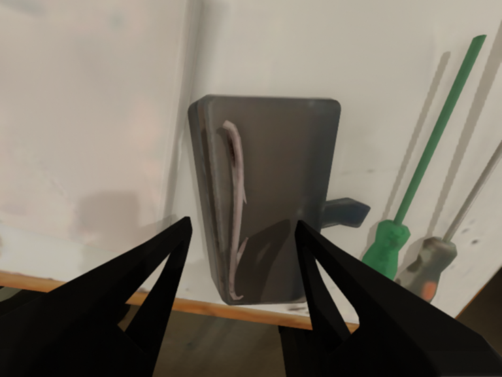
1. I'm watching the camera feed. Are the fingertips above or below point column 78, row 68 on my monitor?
below
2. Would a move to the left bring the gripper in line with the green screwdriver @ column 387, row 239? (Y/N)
N
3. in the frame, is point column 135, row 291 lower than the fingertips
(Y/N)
Y
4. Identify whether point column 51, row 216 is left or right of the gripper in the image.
left
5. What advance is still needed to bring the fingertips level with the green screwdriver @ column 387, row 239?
1.1 centimetres
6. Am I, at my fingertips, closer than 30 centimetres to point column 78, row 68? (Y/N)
Y
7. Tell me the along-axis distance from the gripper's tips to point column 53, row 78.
4.0 centimetres
